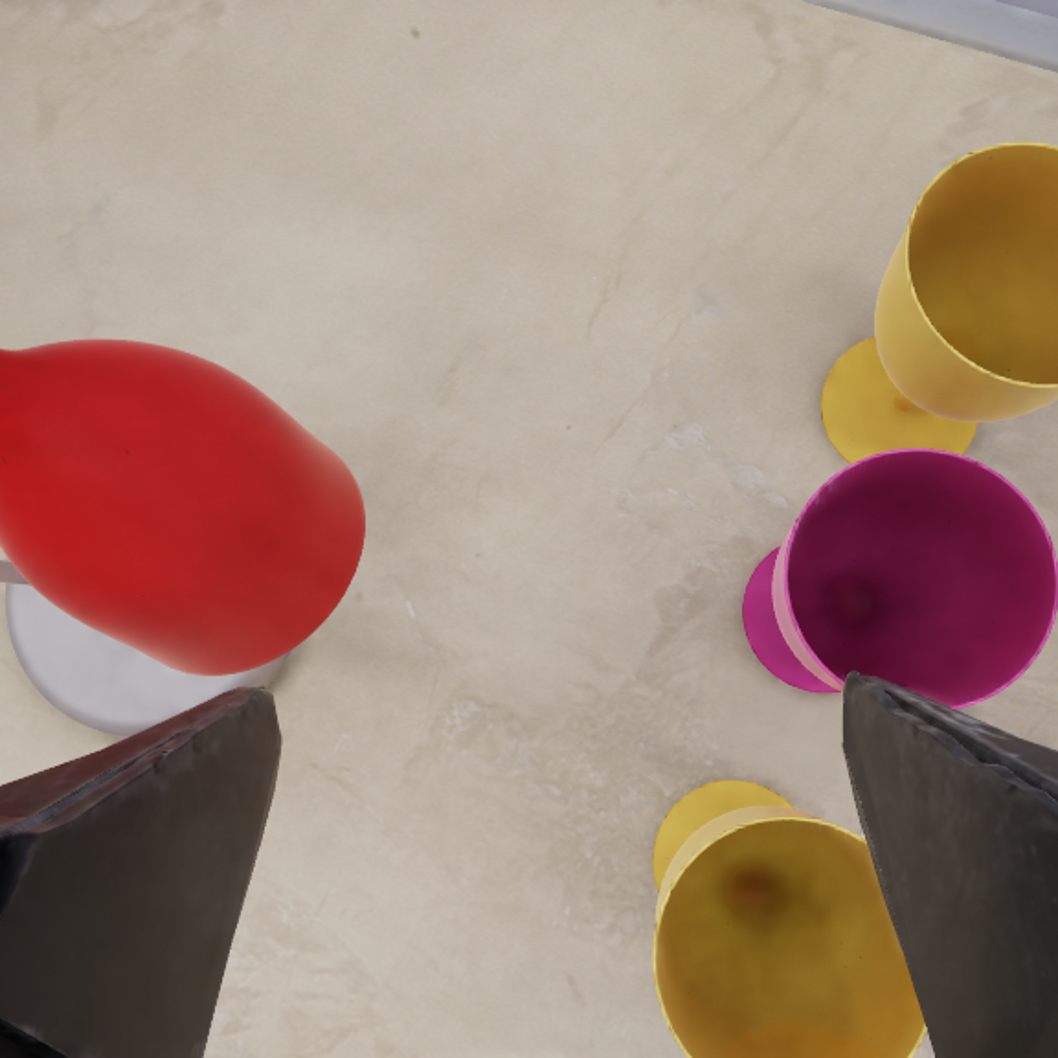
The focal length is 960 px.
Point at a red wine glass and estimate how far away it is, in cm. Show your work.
Pixel: (234, 513)
Edges: (61, 609), (191, 354)
Span in the image = √((191 - 61)² + (609 - 354)²) = 286 px
Actual span ≈ 7.2 cm
Depth = focal length · actual span / span in the image = 960 · 7.2 / 286 = 24.2 cm
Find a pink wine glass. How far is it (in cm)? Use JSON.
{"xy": [834, 597], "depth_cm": 40.4}
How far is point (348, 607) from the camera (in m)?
0.48
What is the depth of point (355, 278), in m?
0.51
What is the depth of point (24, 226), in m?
0.53
